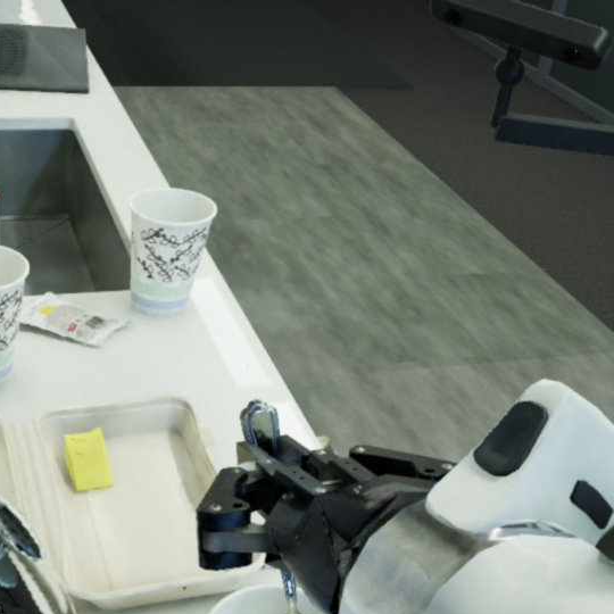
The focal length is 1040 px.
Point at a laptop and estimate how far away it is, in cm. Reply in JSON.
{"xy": [2, 46], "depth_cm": 179.4}
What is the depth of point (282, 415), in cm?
95.2
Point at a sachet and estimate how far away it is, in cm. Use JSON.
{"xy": [96, 328], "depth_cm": 104.2}
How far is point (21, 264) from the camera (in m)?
0.92
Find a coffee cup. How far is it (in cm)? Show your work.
Pixel: (163, 220)
Endpoints: (172, 188), (172, 315)
Apparent size = 315 - 188 = 127 px
True size: about 13.2 cm
Distance from the camera = focal length * true size / apparent size = 1040 * 13.2 / 127 = 108.1 cm
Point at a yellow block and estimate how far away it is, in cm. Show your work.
Pixel: (93, 475)
Endpoints: (67, 465), (106, 456)
Apparent size = sqrt((106 - 67)^2 + (465 - 456)^2) = 40 px
True size: about 3.2 cm
Distance from the camera = focal length * true size / apparent size = 1040 * 3.2 / 40 = 83.2 cm
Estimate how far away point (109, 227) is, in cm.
136.2
